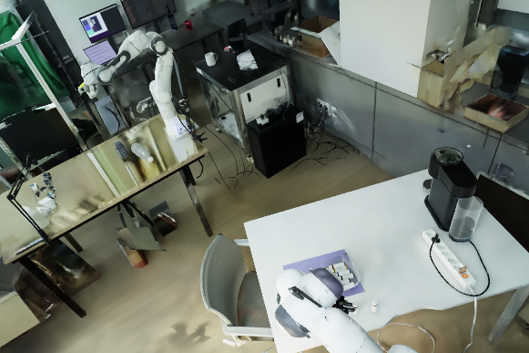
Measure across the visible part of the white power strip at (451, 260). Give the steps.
Physical size ≈ 26.4 cm
Opposite edges: (438, 243), (476, 291)
Size in the image = sqrt((476 - 438)^2 + (291 - 243)^2) = 61 px
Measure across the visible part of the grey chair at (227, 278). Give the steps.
Physical size ≈ 59.6 cm
Opposite edges: (216, 235), (244, 343)
Size in the image = sqrt((244 - 216)^2 + (343 - 235)^2) = 112 px
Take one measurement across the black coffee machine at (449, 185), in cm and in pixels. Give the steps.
Physical size ≈ 40.4 cm
Opposite edges: (445, 231), (454, 148)
Size in the image = sqrt((454 - 445)^2 + (231 - 148)^2) = 83 px
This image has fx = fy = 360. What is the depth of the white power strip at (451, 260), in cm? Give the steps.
Distance = focal length * physical size / size in the image = 360 * 26.4 / 61 = 155.8 cm
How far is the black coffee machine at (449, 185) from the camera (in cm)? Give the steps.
Distance = focal length * physical size / size in the image = 360 * 40.4 / 83 = 175.2 cm
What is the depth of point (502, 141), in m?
2.14
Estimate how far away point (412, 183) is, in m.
2.06
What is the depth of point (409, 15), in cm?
223.6
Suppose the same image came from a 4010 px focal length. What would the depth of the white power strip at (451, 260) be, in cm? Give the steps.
Distance = focal length * physical size / size in the image = 4010 * 26.4 / 61 = 1735.5 cm
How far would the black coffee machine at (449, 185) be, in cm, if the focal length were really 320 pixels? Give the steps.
Distance = focal length * physical size / size in the image = 320 * 40.4 / 83 = 155.8 cm
